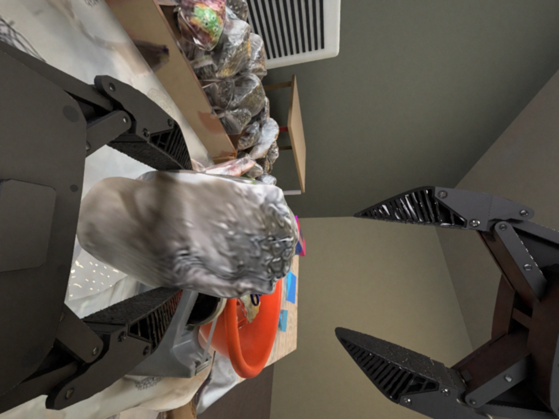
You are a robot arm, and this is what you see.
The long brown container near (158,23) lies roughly 12.4 inches from the fingertips.
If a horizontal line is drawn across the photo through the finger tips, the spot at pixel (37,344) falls below it.
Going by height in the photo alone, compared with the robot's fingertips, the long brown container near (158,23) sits higher.
